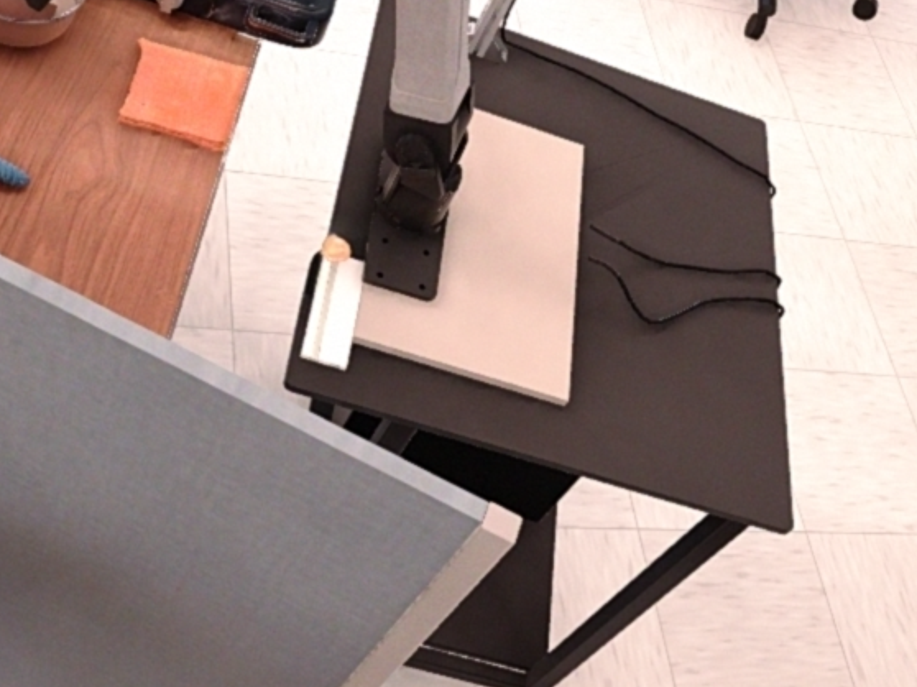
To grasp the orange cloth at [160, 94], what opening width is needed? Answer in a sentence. That'd be about 9.9 centimetres.
